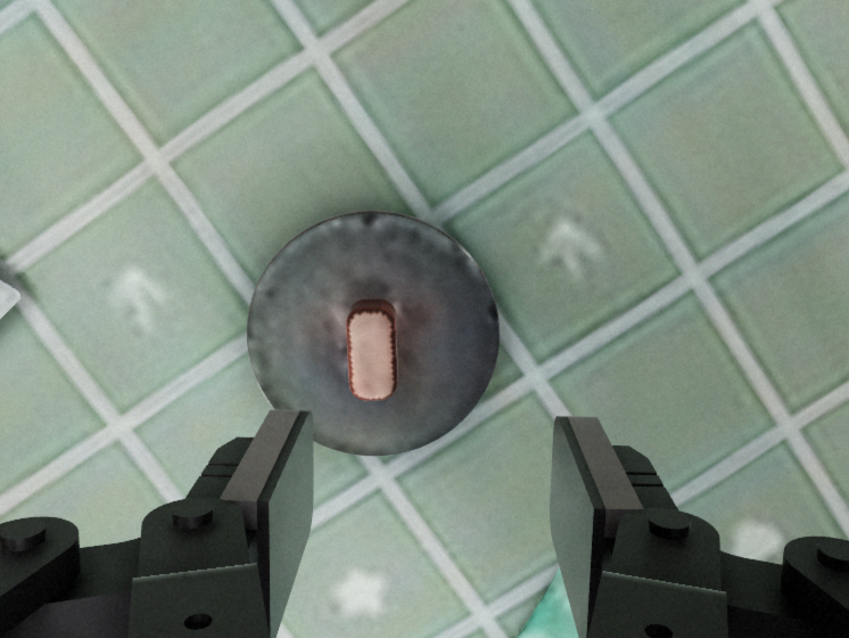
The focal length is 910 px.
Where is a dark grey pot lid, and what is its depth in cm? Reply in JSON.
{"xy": [357, 346], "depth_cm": 20.6}
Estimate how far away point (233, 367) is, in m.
0.237
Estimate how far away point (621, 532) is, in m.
0.111
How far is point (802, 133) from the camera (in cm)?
22.8
